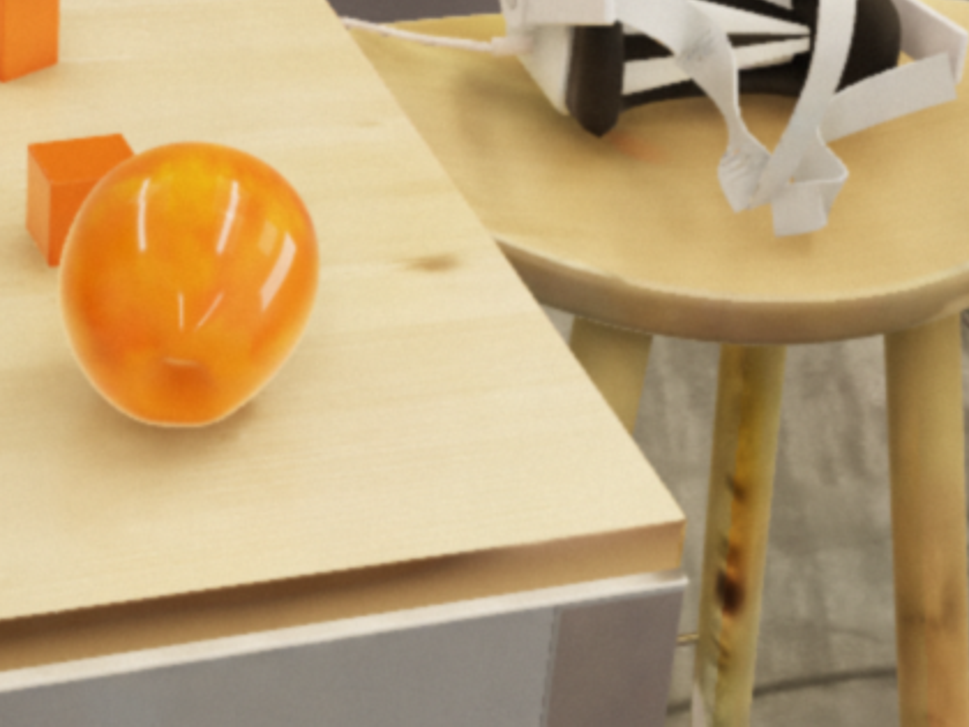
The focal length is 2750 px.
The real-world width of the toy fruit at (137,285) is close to 84 mm.
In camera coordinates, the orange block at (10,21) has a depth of 1007 mm.
